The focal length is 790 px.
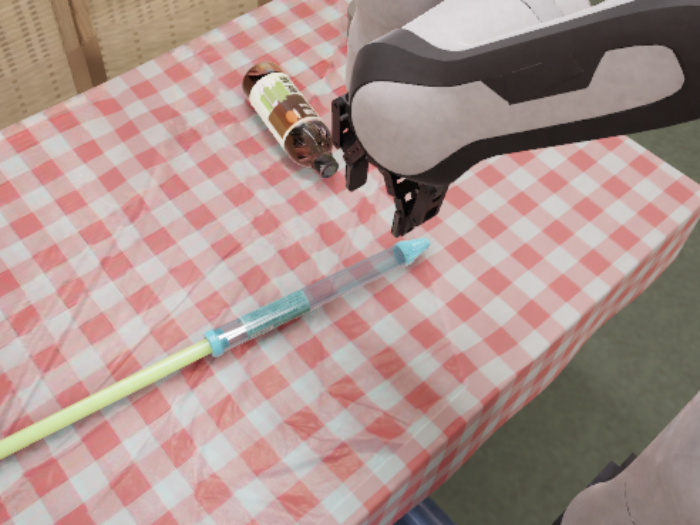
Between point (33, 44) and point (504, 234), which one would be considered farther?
point (33, 44)

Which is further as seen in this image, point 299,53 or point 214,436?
point 299,53

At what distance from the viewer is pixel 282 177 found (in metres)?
1.064

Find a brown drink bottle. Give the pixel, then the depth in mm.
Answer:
(278,93), 1063 mm

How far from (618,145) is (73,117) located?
78.1 cm

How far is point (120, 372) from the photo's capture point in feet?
2.890

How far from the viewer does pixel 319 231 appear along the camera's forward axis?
1.016 m

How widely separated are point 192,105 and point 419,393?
53.8 cm

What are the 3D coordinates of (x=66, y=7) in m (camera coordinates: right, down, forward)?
(-0.459, -0.412, 1.244)

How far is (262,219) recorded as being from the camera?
1020 mm

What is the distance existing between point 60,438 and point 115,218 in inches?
11.76

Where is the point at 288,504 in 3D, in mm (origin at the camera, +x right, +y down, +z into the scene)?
(-63, 246, 811)

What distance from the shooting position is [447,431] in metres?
0.870

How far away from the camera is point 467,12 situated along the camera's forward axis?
47.6 cm

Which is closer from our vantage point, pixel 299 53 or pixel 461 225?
pixel 461 225

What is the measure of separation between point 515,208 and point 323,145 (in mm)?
270

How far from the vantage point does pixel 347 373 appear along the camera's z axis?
0.901 metres

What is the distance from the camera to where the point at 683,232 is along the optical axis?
1.122 metres
